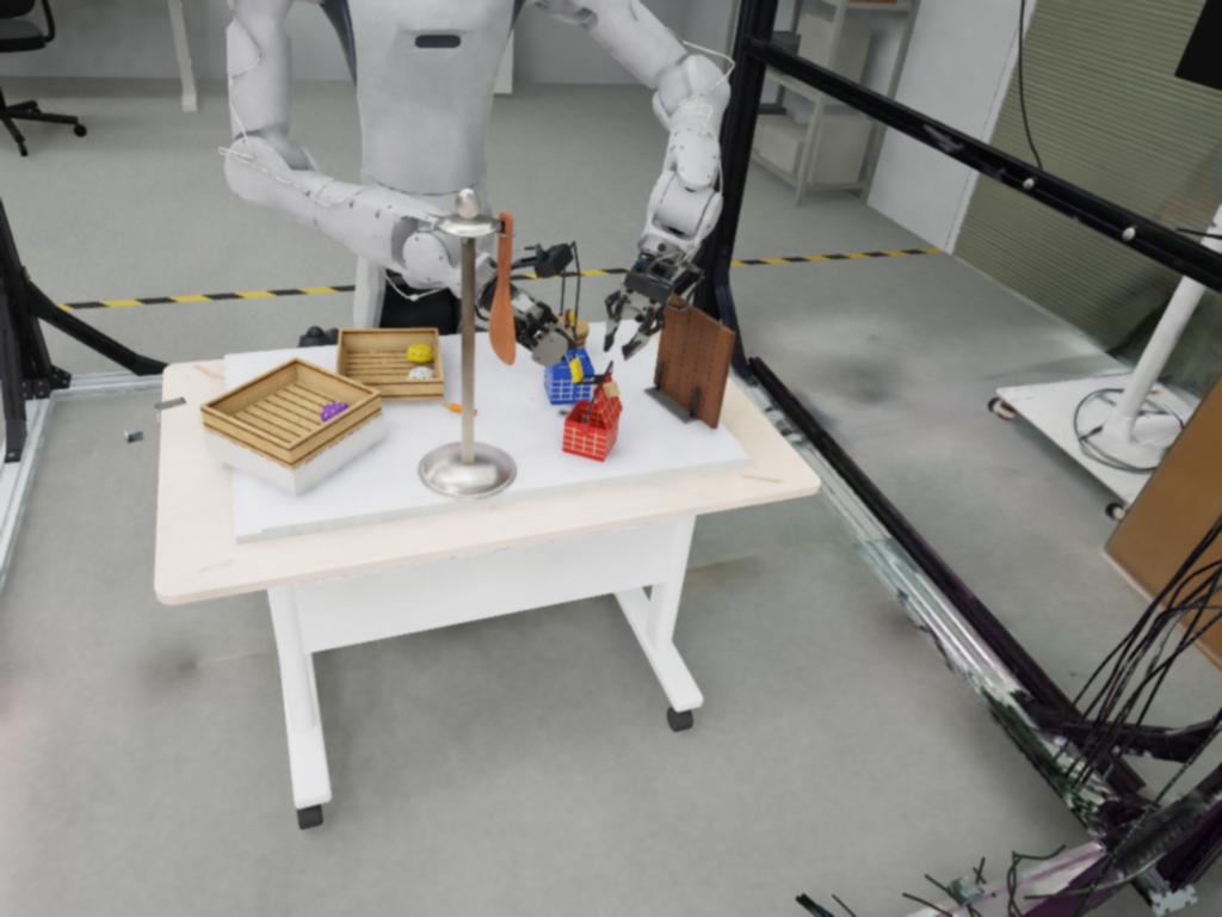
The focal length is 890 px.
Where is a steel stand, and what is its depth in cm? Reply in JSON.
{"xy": [476, 480], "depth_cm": 132.2}
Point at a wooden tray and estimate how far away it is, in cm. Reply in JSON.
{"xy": [291, 410], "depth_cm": 135.7}
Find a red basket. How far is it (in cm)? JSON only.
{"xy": [593, 429], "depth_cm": 138.2}
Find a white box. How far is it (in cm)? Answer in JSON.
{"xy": [368, 434], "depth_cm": 136.4}
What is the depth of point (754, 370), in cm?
299.7
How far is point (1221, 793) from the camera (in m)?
1.411
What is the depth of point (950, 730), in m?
1.855
